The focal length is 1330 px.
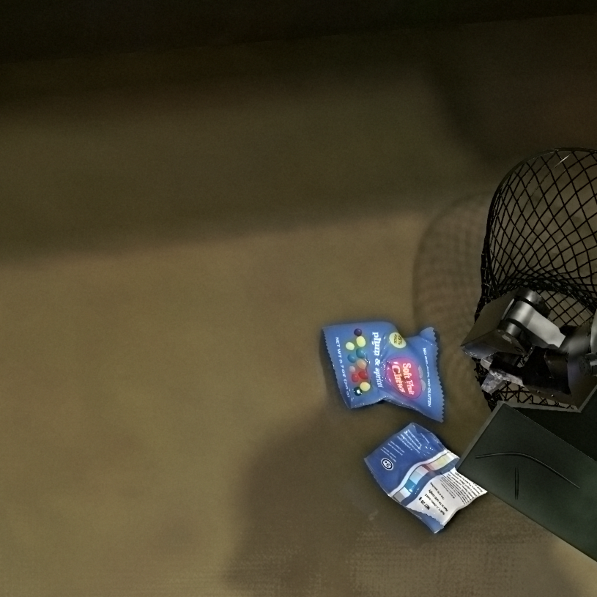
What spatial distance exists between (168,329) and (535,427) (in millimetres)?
351

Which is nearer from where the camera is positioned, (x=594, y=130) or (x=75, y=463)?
(x=75, y=463)

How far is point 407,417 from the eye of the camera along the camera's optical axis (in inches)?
34.36

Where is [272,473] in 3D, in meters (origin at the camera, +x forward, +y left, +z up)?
(0.828, 0.016, -0.109)

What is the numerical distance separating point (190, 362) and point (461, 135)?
0.973ft

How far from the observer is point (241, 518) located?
807mm

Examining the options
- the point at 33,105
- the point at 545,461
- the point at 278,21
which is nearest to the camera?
the point at 545,461

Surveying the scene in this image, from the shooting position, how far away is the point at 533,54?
3.506 ft

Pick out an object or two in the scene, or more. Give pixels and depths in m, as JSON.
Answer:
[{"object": "blue snack packet", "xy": [360, 353], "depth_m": 0.875}, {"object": "black wire mesh basket", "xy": [573, 294], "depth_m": 0.957}]

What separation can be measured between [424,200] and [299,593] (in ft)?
1.035

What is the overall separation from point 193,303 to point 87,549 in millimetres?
183

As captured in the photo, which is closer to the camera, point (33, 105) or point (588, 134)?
point (33, 105)

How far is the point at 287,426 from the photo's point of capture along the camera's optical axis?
2.777ft

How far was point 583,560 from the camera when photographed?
2.804ft

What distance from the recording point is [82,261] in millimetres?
867

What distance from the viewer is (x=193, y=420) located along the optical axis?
831 millimetres

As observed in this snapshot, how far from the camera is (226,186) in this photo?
92.6cm

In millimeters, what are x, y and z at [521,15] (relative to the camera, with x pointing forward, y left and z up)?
(1080, -180, 229)
